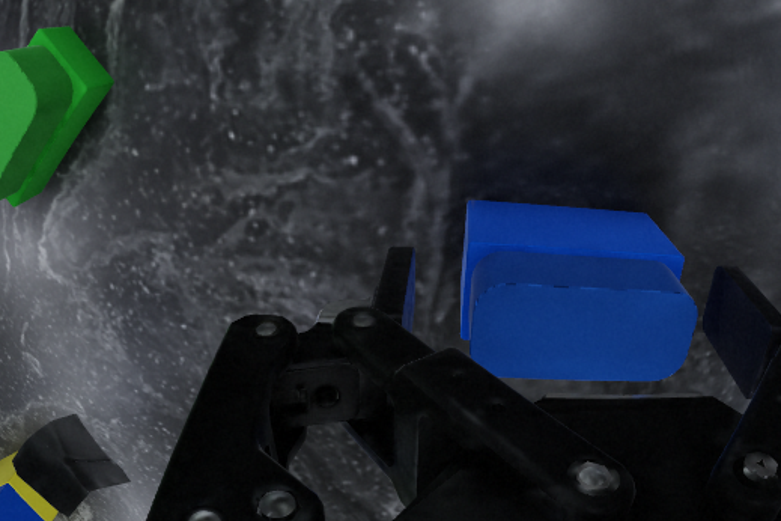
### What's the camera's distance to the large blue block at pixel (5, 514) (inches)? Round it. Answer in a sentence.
In camera coordinates, the large blue block at pixel (5, 514) has a depth of 7 in.

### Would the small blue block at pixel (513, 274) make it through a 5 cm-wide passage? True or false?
False

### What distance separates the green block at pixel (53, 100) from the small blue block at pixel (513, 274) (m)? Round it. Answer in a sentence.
The real-world distance between the green block at pixel (53, 100) and the small blue block at pixel (513, 274) is approximately 0.15 m.

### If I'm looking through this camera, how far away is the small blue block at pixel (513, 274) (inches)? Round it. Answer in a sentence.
Relative to the camera, the small blue block at pixel (513, 274) sits at a depth of 6 in.

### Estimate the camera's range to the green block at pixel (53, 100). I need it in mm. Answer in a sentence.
The green block at pixel (53, 100) appears at a camera distance of 145 mm.

